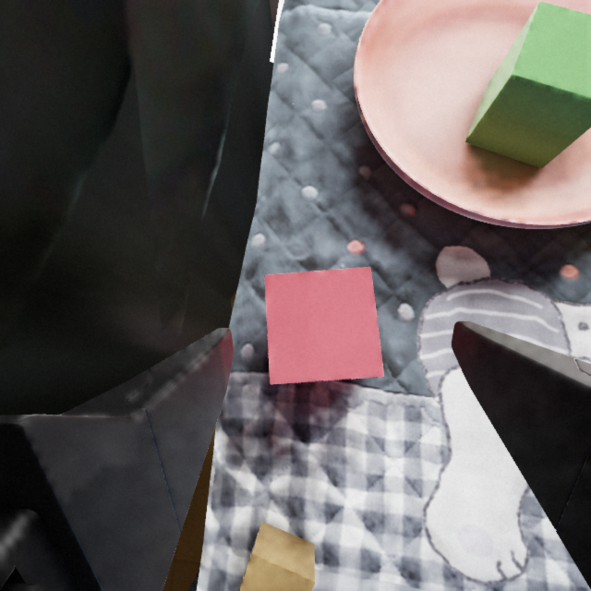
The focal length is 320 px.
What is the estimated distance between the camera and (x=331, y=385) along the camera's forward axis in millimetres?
184

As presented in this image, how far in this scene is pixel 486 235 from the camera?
0.198m

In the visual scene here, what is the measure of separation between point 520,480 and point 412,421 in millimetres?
62

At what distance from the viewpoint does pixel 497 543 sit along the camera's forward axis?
16.4 centimetres

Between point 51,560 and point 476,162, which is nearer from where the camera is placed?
point 51,560

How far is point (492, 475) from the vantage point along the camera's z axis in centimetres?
17.1

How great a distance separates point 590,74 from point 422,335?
0.497ft

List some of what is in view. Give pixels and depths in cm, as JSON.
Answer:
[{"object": "green cube", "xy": [543, 126], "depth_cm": 17.3}, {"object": "red cube", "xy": [345, 344], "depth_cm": 14.0}]

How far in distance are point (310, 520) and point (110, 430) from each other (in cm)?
15.8

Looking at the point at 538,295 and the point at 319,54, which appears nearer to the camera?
the point at 538,295

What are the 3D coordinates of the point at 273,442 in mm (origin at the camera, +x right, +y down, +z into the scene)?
(-12, 83, 179)

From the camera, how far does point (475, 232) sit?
20.0cm

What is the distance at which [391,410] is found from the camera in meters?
0.178

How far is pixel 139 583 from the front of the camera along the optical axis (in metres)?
0.060

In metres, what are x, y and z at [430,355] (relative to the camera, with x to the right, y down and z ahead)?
(0.078, 0.035, 0.184)

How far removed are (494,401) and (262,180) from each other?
0.183m

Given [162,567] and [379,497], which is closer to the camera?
[162,567]

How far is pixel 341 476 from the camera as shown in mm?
173
